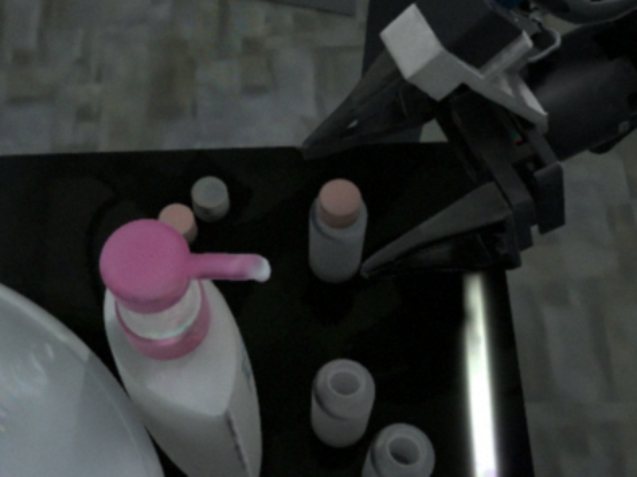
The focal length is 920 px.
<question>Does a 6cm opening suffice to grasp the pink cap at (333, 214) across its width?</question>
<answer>Yes.</answer>
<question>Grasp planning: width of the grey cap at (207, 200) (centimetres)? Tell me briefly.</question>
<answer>The grey cap at (207, 200) measures 2.4cm across.</answer>
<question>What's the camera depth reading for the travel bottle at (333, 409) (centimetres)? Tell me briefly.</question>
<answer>The estimated depth of the travel bottle at (333, 409) from the camera is 47.1cm.</answer>
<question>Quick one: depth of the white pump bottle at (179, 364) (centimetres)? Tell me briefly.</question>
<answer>Looking through the camera, the white pump bottle at (179, 364) is about 36.7cm away.</answer>
